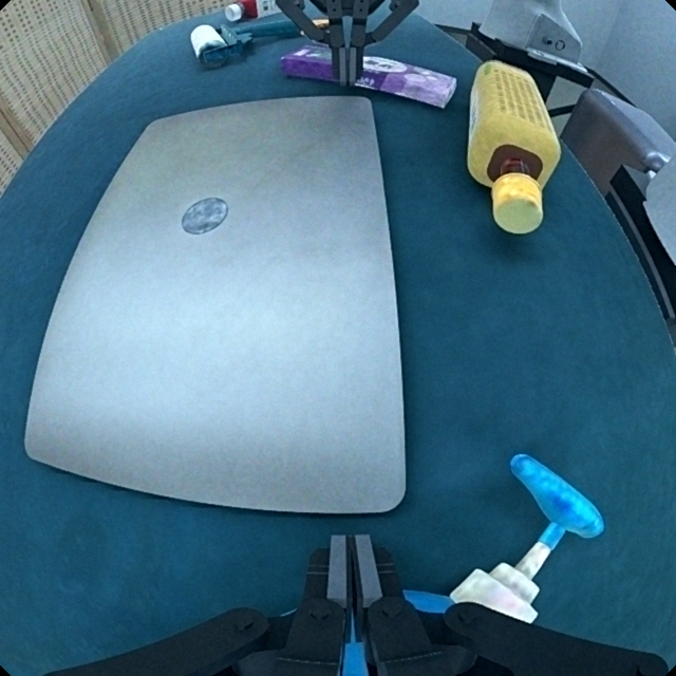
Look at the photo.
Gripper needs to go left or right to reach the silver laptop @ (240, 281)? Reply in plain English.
For alignment with the silver laptop @ (240, 281), the direction of travel is left.

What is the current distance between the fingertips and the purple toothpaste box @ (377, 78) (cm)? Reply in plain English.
The Euclidean distance from the gripper fingertips to the purple toothpaste box @ (377, 78) is 36.3 cm.

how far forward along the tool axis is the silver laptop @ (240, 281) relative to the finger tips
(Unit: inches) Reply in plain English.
Projected onto the approach axis, the distance from the fingertips to the silver laptop @ (240, 281) comes to 2.1 in.

